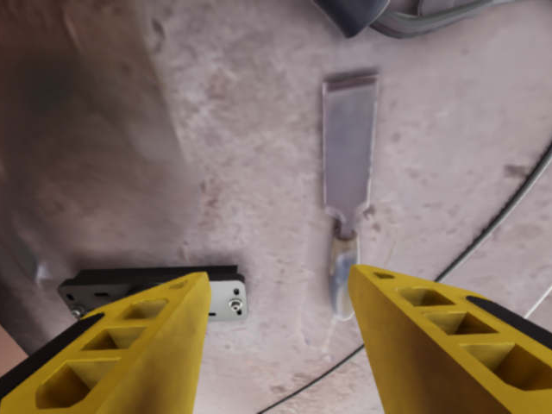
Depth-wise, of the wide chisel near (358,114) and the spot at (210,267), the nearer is the wide chisel near (358,114).
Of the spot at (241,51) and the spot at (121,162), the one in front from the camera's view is the spot at (241,51).
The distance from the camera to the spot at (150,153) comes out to 19 cm.
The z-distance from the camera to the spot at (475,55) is 17 cm.
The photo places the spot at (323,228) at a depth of 24 cm.
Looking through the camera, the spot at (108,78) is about 16 cm away.
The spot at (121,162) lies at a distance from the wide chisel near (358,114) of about 20 cm.
